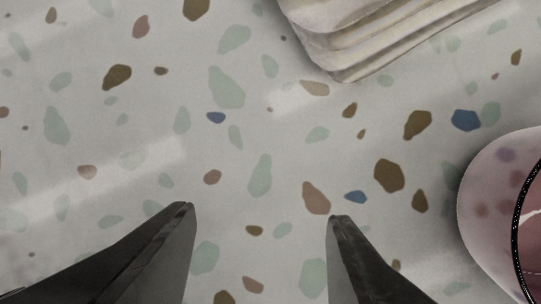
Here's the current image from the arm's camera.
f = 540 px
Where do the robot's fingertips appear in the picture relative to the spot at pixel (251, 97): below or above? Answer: In the picture, the robot's fingertips are below the spot at pixel (251, 97).
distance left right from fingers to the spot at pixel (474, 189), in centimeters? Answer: From here, 9.0 cm right.
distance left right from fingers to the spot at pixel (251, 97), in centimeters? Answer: From here, 1.7 cm left.
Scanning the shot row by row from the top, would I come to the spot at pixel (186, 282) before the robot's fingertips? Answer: Nope.
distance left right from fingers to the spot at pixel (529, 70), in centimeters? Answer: From here, 12.9 cm right.
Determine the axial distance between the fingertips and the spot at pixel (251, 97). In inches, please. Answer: About 4.8 in, forward only.
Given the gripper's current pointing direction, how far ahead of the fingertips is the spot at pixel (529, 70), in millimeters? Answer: 135 mm.
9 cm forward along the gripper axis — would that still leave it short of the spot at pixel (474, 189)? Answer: nope
